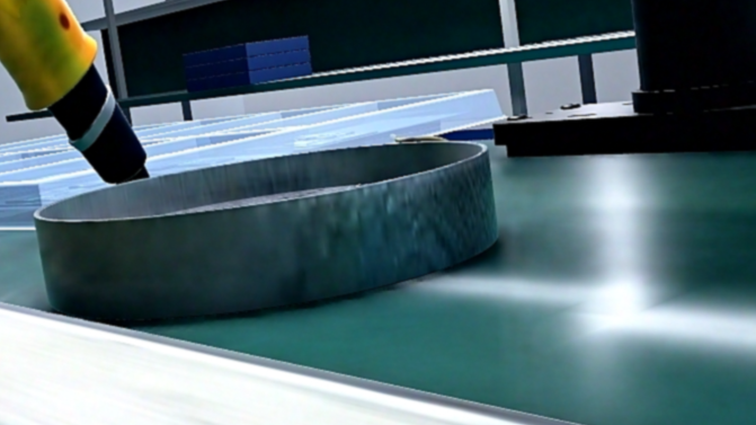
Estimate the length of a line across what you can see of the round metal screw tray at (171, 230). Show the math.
True size: about 11.8 cm
Edge pixels: (41, 265), (494, 200)
Size in the image = sqrt((494 - 41)^2 + (265 - 200)^2) = 458 px
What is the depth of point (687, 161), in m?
0.401
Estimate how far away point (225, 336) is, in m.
0.236
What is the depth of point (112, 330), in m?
0.231
